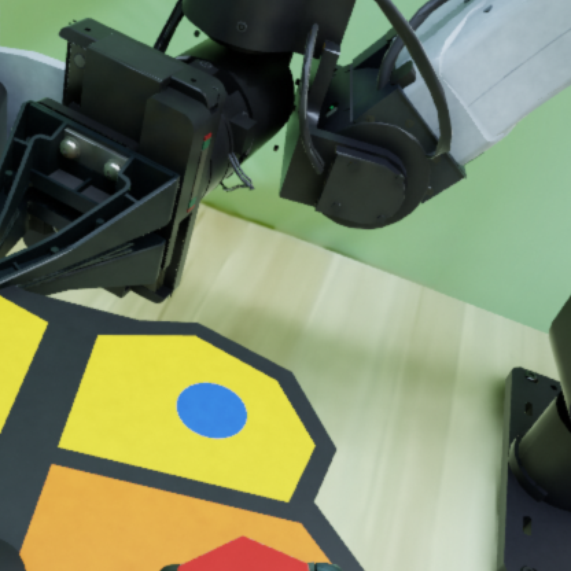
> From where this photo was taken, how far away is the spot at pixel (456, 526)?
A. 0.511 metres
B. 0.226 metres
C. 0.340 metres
A
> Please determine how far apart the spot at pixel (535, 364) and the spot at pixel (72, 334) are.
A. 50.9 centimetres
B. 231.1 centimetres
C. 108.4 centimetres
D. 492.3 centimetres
A
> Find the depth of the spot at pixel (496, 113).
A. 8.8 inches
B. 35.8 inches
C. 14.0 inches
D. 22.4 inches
C
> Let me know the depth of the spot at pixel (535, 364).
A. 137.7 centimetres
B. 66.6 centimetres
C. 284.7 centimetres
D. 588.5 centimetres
B
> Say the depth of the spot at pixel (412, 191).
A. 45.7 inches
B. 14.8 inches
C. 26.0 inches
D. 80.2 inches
B
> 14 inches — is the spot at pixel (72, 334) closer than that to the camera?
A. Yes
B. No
A
